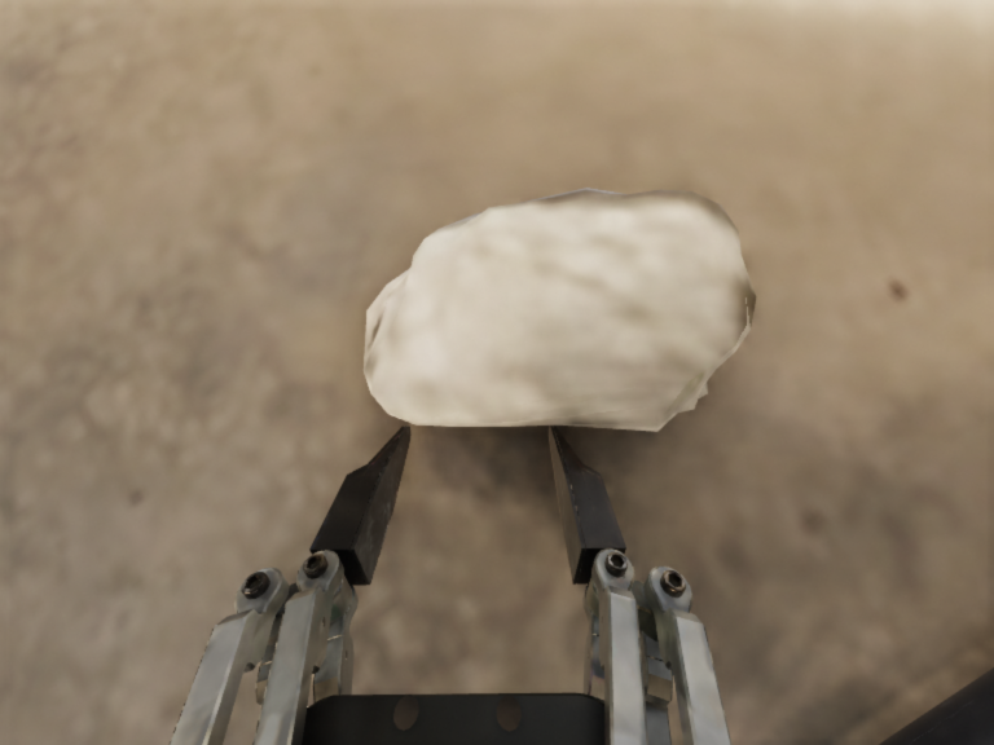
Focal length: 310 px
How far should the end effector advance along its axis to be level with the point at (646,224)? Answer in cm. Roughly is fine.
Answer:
2
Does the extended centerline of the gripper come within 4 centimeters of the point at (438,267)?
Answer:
No.
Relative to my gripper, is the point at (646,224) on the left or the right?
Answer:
right
